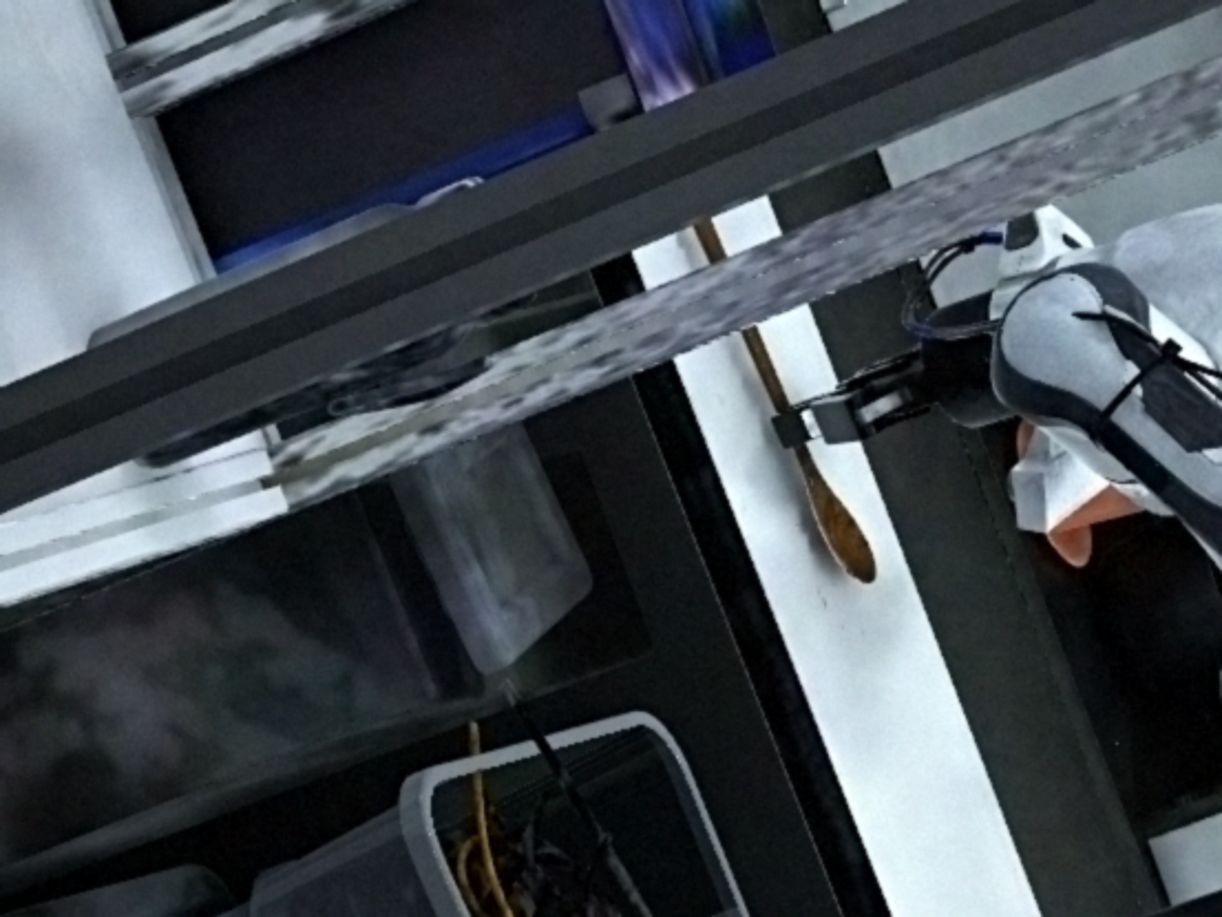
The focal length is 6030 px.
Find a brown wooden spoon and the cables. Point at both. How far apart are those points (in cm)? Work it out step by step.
Brown wooden spoon: at (849, 549), depth ≈ 371.4 cm
Cables: at (513, 891), depth ≈ 392.0 cm
Offset in the image plane ≈ 31.0 cm
Depth offset = 392.0 - 371.4 = 20.6 cm
Distance = √(offset in the image plane² + depth offset²) = √(31.0² + 20.6²) = 37.2 cm
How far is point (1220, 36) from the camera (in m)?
3.721
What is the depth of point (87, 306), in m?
3.214
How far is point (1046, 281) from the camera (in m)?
3.428
